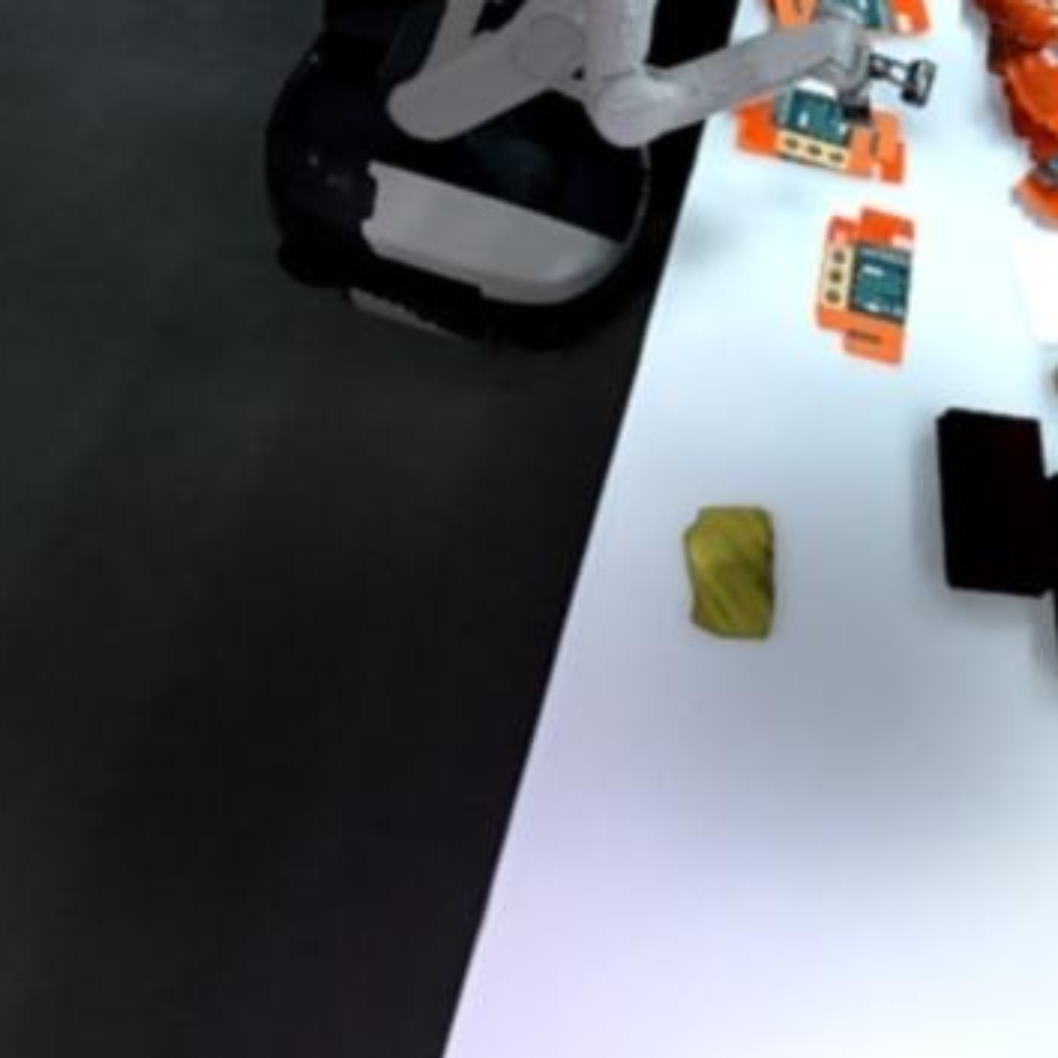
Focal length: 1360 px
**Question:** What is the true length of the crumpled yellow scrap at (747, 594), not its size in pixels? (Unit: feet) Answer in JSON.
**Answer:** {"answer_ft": 0.6}

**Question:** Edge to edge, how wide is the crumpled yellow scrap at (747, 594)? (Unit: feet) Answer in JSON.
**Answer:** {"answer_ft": 0.4}

